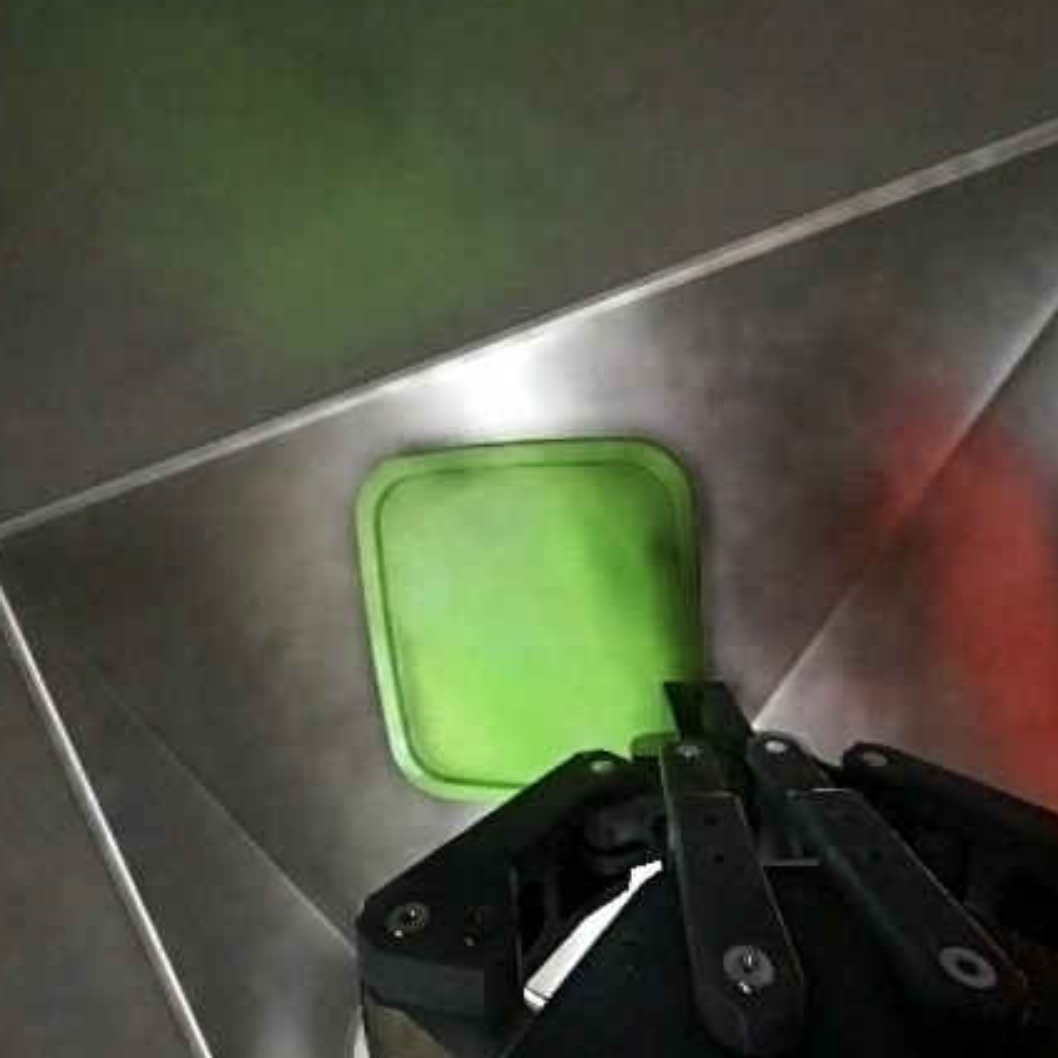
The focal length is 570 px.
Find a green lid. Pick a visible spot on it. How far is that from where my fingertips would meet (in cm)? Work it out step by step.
Where the fingertips would meet: pixel (691, 712), depth ≈ 16.8 cm
Green lid: pixel (555, 600), depth ≈ 16.6 cm
Ahead = object depth - fingertip depth = 16.6 - 16.8 = -0.2 cm
Right of the fingertips ≈ -4.0 cm
Down from the fingertips ≈ -3.3 cm
Total distance = sqrt(ahead^2 + right^2 + down^2) = sqrt((-0.2)^2 + (-4.0)^2 + (-3.3)^2) = 5.2 cm
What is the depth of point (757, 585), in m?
0.16
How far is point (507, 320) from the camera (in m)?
0.15
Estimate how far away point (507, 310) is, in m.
0.14
